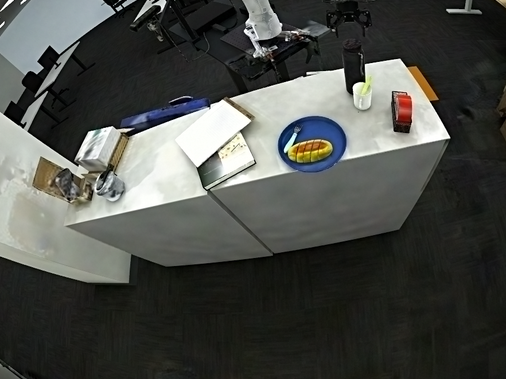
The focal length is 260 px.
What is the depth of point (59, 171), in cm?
124.0
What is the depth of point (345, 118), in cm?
87.8
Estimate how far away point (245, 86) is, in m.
2.360
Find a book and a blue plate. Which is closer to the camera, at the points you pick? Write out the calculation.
Book: at (233, 149), depth ≈ 97.6 cm
Blue plate: at (331, 135), depth ≈ 86.9 cm
Comparison: 86.9 < 97.6
Answer: blue plate
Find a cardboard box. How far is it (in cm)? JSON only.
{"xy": [47, 183], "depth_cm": 116.3}
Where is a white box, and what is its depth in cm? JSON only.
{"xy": [106, 143], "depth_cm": 121.0}
